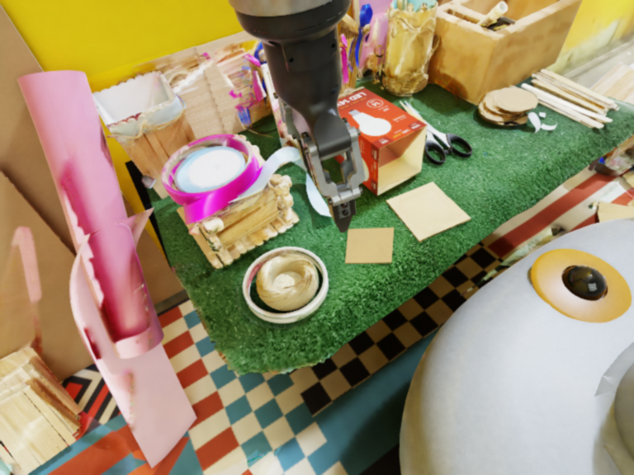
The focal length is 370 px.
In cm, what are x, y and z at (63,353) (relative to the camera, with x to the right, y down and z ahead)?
(-42.9, 19.7, 62.5)

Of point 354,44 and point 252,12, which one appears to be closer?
point 252,12

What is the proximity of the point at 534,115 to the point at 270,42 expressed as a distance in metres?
0.470

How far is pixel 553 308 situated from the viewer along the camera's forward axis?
38.4cm

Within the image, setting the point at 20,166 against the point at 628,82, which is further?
the point at 628,82

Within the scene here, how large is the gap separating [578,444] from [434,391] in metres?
0.118

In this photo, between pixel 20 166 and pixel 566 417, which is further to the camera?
pixel 20 166

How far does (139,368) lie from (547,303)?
54.0 cm

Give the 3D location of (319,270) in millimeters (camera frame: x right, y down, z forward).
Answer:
(3, 36, 409)

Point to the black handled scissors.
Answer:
(444, 138)

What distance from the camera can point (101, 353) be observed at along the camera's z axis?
50.8 cm

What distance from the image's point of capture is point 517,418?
1.064 ft

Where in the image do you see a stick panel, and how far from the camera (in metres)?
(15, 379), 0.571 metres

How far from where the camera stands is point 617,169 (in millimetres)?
831

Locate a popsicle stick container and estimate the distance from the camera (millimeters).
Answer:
(153,114), 430 millimeters

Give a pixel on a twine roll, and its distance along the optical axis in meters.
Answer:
(281,272), 0.405 meters

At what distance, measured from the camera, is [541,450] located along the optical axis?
1.011 feet

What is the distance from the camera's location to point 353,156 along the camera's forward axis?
0.267m

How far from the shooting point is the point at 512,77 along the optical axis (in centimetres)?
59.3

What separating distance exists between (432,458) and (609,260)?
296mm

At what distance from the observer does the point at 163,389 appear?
1.849 feet
